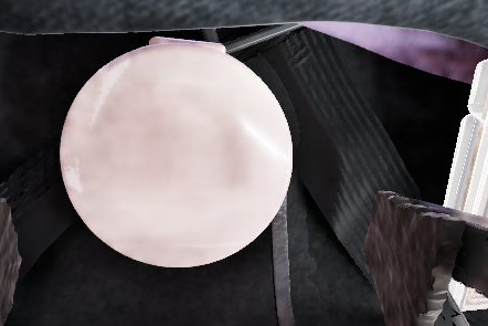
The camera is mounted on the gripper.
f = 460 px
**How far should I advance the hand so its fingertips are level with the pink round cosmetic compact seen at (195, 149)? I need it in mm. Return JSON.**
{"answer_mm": 21}

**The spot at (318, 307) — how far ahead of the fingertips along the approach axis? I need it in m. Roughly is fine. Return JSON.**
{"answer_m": 0.02}

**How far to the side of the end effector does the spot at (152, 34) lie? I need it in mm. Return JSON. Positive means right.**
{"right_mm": -12}

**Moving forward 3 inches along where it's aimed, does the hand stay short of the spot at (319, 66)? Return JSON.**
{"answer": false}

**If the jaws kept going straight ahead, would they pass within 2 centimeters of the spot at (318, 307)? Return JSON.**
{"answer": false}

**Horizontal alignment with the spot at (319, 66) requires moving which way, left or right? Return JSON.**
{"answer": "right"}

